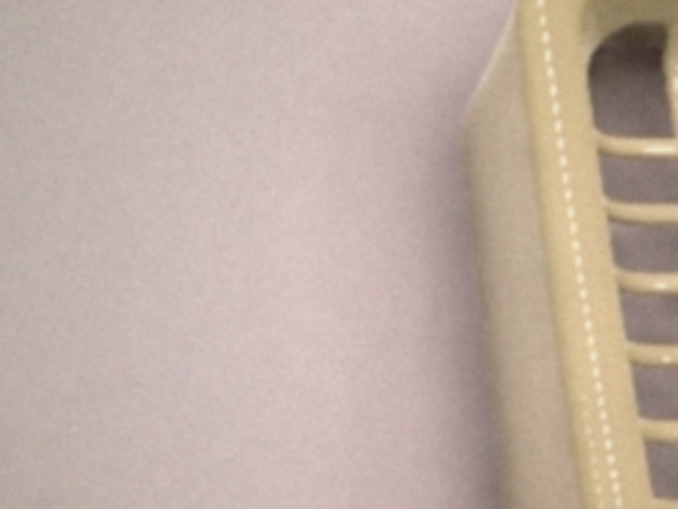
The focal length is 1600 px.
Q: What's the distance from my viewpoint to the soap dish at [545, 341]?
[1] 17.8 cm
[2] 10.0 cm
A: 1
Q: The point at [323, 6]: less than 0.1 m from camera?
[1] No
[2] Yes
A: 1
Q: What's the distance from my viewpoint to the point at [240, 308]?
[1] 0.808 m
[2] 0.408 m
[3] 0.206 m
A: 3
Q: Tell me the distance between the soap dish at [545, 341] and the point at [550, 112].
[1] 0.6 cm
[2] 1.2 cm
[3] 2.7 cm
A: 3
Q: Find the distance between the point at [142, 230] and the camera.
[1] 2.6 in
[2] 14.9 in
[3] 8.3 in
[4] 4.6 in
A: 3
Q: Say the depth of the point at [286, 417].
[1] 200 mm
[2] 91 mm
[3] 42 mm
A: 1
